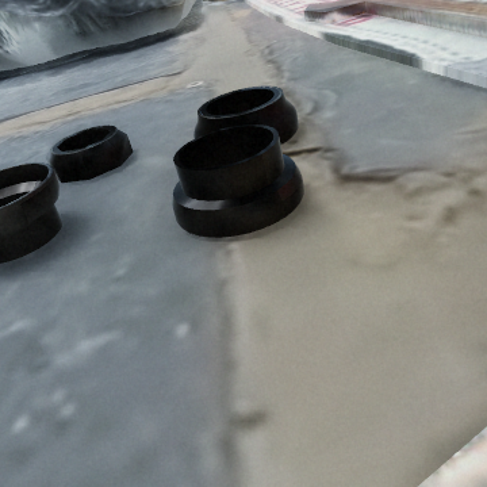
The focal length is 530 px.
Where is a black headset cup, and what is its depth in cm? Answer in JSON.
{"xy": [230, 198], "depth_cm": 13.8}
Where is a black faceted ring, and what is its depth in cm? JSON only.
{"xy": [110, 148], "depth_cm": 20.4}
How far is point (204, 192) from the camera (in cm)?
13.9
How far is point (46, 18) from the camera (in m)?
0.435
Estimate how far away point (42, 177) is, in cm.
17.7
